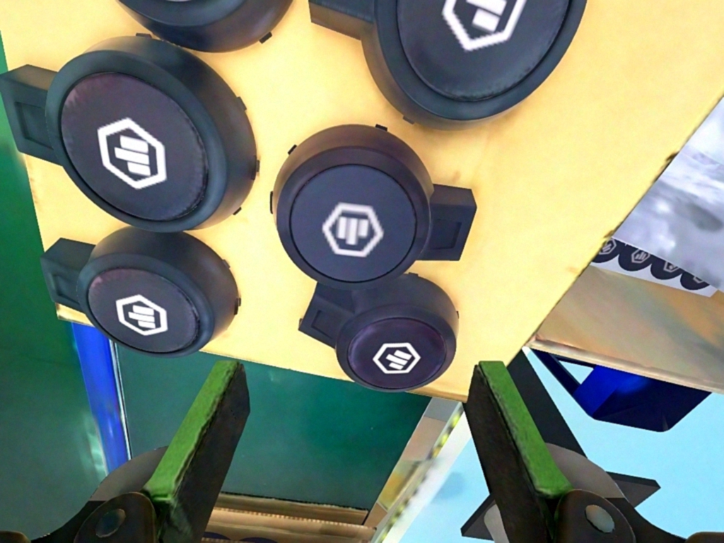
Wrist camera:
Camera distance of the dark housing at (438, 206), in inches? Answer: 6.6in
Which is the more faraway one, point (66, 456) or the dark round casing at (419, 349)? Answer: point (66, 456)
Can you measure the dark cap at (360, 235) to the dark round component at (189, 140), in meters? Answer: 0.089m
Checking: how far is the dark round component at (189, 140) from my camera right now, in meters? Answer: 0.145m
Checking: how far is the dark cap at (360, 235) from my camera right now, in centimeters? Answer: 16.6cm
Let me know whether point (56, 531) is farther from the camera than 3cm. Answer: yes
